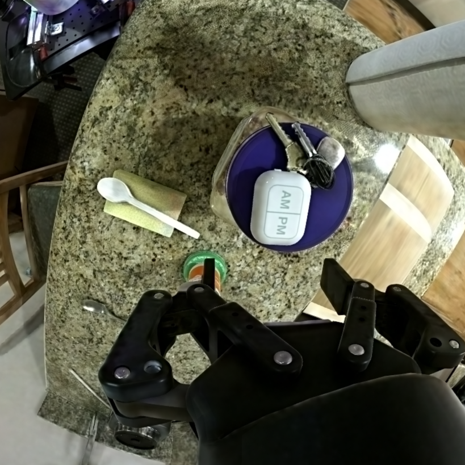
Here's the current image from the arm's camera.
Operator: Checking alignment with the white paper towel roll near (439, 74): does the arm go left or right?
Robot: right
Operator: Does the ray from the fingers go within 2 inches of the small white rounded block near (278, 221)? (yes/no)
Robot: yes
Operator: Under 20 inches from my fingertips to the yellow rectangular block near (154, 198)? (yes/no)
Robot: yes
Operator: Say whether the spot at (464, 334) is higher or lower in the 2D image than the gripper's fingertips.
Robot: lower
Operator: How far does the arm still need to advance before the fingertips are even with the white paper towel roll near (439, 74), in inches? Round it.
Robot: 1 inch
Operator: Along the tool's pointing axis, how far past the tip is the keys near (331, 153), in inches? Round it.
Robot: 2 inches
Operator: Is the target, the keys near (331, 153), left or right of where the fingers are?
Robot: right
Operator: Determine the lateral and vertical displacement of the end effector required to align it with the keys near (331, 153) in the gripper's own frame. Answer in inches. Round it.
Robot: right by 2 inches and up by 3 inches
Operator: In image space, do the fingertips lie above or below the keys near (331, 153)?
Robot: below
